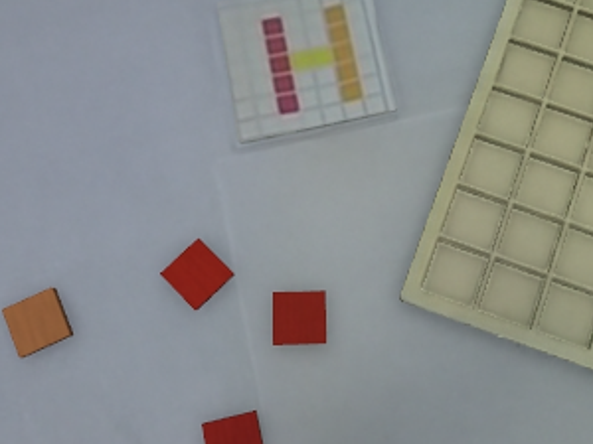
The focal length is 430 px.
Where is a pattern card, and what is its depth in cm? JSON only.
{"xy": [335, 64], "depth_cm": 22.8}
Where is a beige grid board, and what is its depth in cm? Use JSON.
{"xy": [570, 216], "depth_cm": 21.4}
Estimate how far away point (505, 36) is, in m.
0.228
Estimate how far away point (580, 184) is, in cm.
21.6
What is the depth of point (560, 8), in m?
0.233
